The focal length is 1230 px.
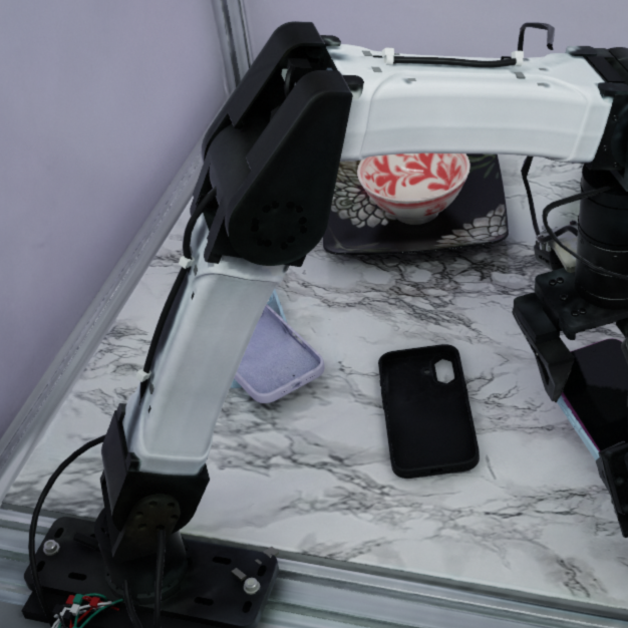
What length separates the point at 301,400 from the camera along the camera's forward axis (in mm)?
1140

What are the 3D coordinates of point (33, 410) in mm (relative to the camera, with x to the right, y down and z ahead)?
(-271, 94, 1197)

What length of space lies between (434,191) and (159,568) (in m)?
0.591

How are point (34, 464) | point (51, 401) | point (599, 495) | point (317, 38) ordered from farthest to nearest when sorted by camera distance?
point (51, 401) → point (34, 464) → point (599, 495) → point (317, 38)

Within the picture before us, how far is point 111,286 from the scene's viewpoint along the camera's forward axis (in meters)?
1.322

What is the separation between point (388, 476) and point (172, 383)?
285 mm

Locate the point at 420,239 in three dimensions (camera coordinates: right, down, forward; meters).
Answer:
(0.112, -0.078, 1.287)

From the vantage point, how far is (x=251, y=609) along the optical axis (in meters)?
0.950

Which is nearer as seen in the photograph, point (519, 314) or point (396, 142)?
point (396, 142)

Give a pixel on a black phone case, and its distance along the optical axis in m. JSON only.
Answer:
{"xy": [415, 445], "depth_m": 1.076}

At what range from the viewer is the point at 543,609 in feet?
3.088

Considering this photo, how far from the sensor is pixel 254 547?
1.020m

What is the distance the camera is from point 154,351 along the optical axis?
84.6 cm

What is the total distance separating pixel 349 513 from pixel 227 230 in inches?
14.42

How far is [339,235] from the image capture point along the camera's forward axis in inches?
50.96

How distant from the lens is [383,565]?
98.7cm

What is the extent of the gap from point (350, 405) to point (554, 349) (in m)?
0.262

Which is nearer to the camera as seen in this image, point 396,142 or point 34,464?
point 396,142
